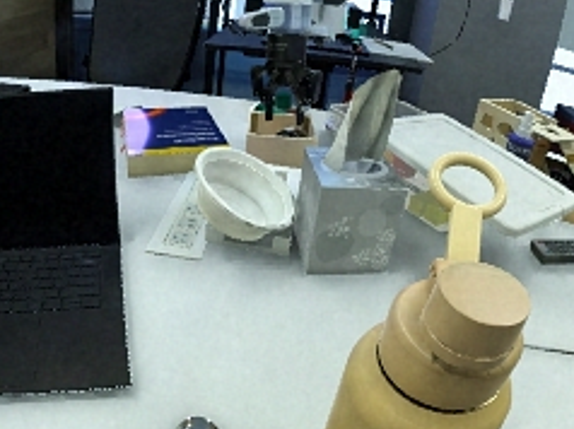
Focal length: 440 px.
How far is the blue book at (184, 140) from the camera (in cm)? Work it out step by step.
Actual size ~ 18.6 cm
Opposite edges: (125, 143), (226, 139)
Apparent size = sqrt((226 - 125)**2 + (143 - 139)**2) = 101 px
Depth = focal length * actual size / apparent size = 440 * 18.6 / 101 = 81.0 cm
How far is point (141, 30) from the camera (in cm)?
135.3
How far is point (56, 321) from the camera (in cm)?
40.3
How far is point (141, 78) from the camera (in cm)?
134.4
